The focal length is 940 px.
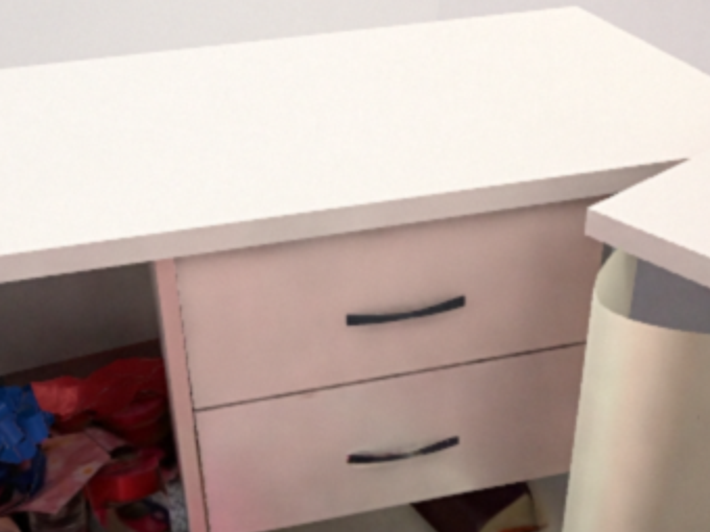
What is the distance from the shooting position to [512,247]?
884 mm

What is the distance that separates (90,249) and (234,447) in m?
0.270

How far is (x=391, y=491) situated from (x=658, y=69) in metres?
0.556

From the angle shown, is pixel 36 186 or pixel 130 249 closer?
pixel 130 249

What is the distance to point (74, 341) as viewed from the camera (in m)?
1.323

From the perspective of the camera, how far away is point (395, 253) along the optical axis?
2.801ft

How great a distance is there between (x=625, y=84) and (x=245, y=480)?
586 mm

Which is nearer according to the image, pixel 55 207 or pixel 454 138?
pixel 55 207

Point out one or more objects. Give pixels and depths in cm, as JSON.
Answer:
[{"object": "drawer", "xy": [266, 487], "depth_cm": 95.2}]

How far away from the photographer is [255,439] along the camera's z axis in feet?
3.012

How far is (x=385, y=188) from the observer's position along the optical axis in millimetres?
826

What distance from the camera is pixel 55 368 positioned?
1286 mm

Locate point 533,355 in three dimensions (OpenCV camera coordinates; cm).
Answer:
(17.8, 8.9, 95.7)

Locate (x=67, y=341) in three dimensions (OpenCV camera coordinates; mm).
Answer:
(-410, 108, 1320)

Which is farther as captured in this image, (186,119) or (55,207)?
(186,119)

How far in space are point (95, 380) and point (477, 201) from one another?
0.523m

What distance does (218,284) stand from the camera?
0.821 meters

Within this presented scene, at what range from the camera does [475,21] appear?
1.262m
